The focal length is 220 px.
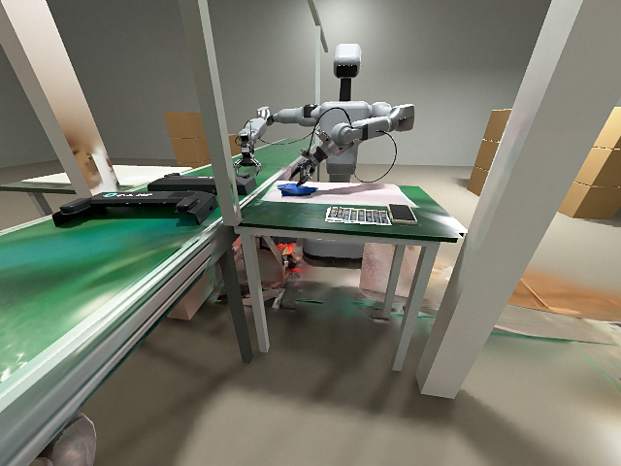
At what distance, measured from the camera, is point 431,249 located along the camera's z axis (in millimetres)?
769

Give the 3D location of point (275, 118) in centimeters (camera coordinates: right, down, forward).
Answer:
(-24.5, -78.8, 153.1)

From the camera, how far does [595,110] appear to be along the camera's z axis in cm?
47.0

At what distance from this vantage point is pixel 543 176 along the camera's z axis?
538 millimetres

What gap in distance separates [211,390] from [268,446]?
352 mm

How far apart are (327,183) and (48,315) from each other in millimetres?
1052

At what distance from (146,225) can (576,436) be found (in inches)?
71.00

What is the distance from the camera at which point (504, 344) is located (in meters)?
1.217

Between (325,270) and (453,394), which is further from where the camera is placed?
(325,270)

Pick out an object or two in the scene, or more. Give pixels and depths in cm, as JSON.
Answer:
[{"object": "pale pink mat", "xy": [346, 194], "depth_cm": 102.2}, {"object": "blue cloth", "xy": [287, 191], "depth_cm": 98.7}, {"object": "black phone", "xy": [407, 216], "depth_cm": 79.3}, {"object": "black plastic housing", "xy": [62, 216], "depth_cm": 76.2}]

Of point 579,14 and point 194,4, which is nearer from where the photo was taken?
point 579,14

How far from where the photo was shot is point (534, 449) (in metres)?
0.830

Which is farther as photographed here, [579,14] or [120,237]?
[120,237]

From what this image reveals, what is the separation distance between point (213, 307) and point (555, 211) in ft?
5.382

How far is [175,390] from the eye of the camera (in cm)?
101.3

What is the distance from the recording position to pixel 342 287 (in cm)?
162.2

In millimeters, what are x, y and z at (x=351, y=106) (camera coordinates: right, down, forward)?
(242, -742, 1298)

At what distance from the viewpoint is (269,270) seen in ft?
5.349
